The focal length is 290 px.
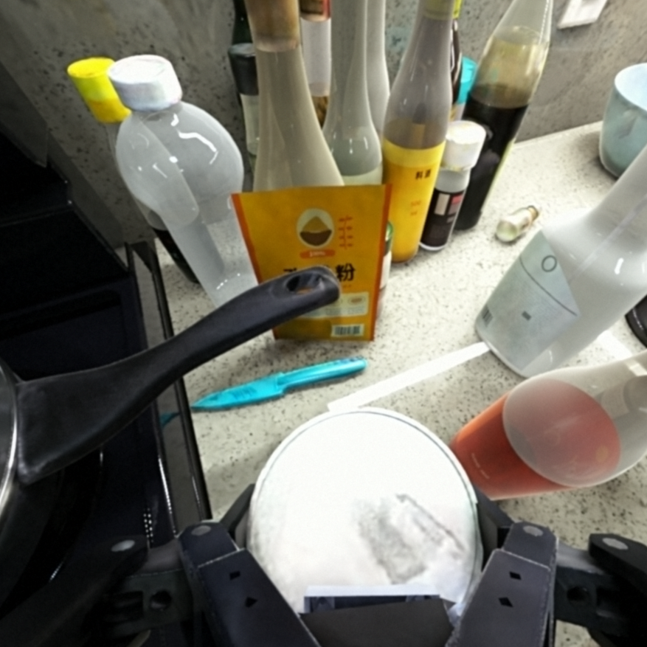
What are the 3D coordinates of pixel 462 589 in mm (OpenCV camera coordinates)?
(47, 90, 74)

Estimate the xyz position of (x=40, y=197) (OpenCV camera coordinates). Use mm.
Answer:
(-233, -93, 298)

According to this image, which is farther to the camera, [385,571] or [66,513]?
[66,513]

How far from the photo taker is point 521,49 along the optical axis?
1.011 ft

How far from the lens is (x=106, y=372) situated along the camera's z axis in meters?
0.192

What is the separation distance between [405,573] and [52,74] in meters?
0.485

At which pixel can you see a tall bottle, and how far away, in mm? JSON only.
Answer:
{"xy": [285, 156], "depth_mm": 244}

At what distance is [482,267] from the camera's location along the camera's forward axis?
0.399m

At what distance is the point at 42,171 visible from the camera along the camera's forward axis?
0.988 ft

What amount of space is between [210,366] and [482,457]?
0.942 ft

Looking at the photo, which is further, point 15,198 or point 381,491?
point 15,198

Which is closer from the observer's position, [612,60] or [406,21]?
[406,21]

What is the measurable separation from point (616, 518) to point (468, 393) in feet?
0.539

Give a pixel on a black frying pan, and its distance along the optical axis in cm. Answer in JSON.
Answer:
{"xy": [60, 402], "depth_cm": 18.2}

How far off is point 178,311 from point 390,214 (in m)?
0.283

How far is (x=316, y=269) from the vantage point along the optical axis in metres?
0.195

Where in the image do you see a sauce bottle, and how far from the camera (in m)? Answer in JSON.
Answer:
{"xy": [581, 412], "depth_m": 0.113}

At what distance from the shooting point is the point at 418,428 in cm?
10.9

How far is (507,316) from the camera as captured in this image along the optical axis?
0.903ft

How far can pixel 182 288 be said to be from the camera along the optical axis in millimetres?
414
